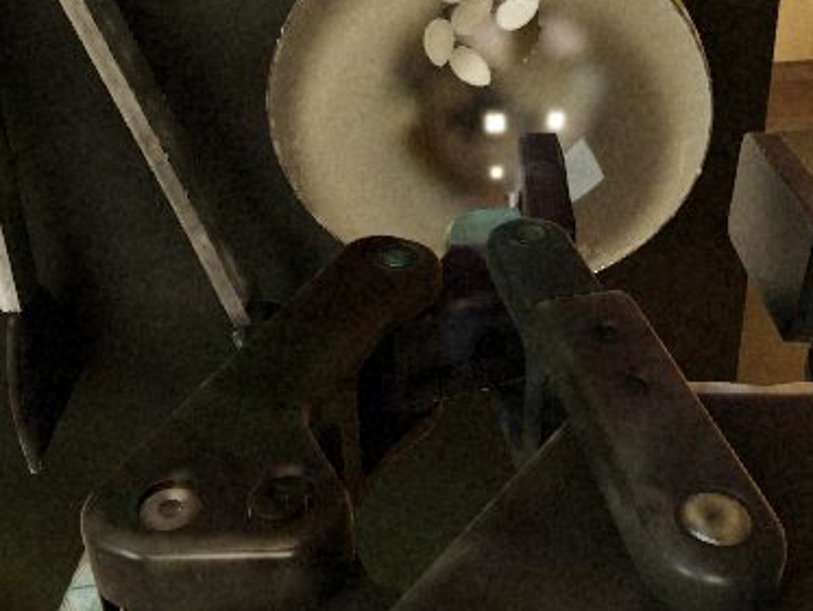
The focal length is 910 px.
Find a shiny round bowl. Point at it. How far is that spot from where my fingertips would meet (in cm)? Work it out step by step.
Where the fingertips would meet: pixel (642, 177), depth ≈ 17.2 cm
Shiny round bowl: pixel (408, 118), depth ≈ 30.3 cm
Forward = object depth − fingertip depth = 30.3 − 17.2 = 13.1 cm
Right of the fingertips ≈ -5.5 cm
Down from the fingertips ≈ -3.0 cm
Straight-line distance = √(forward² + right² + down²) = √(13.1² + (-5.5)² + (-3.0)²) = 14.5 cm
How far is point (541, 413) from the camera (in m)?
0.105
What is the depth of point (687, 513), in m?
0.075
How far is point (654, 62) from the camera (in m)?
0.273
